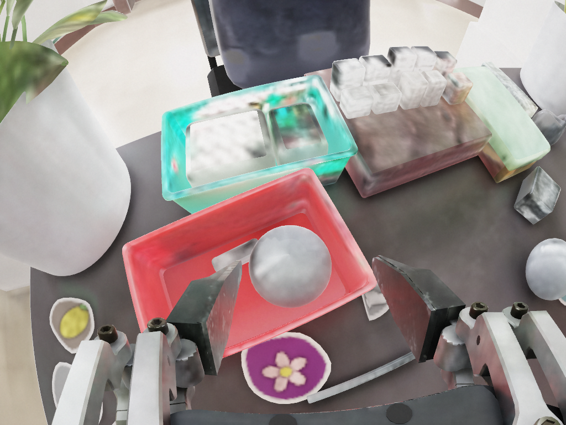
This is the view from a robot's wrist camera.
Query: Looking at the picture, what's the actual width of the grey ball at pixel [295, 278]?
Options: 2.4 centimeters | 5.2 centimeters | 24.8 centimeters | 11.4 centimeters
Result: 5.2 centimeters
Query: Depth of the potted plant at pixel [43, 223] from the viewer?
Options: 14.9 centimeters | 23.0 centimeters
Result: 14.9 centimeters
Query: Tell me how far it is between the potted plant at pixel [43, 223] and the small grey block at pixel [541, 189].
Options: 43.1 centimeters | 25.7 centimeters | 72.2 centimeters | 15.3 centimeters
Result: 43.1 centimeters
